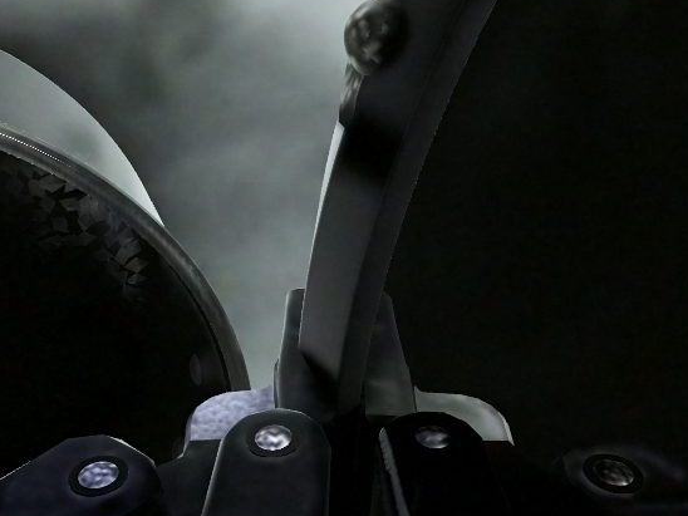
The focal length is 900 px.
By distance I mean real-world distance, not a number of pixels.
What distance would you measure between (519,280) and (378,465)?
8.3 cm

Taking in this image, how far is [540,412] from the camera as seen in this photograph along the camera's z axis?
19.3 centimetres

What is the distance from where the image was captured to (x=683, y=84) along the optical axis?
0.165 meters

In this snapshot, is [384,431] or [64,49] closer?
[384,431]

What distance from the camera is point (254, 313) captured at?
15.81 inches

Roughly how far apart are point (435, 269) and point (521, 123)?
3.0 centimetres

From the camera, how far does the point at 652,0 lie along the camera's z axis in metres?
0.154

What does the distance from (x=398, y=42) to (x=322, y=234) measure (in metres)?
0.026

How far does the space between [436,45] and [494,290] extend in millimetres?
86

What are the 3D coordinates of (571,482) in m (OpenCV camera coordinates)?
(0.023, 0.023, 0.093)

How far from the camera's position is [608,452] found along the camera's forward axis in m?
0.098

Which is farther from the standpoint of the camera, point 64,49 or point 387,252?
point 64,49

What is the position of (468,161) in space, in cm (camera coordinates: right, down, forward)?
(2.1, -1.7, 15.5)

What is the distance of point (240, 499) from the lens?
0.090 meters

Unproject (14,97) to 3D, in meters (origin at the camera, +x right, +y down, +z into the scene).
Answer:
(-0.090, -0.044, 0.241)

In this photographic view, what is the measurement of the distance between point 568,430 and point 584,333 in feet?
0.084

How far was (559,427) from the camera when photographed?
197 mm

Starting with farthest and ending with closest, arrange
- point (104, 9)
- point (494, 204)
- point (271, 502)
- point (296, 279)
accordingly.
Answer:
point (296, 279)
point (104, 9)
point (494, 204)
point (271, 502)

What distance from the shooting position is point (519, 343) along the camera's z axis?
181mm

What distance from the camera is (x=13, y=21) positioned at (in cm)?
30.7

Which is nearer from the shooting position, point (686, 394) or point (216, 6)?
point (686, 394)

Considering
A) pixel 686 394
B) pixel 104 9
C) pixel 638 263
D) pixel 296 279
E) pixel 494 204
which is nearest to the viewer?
pixel 494 204

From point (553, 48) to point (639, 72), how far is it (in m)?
0.019
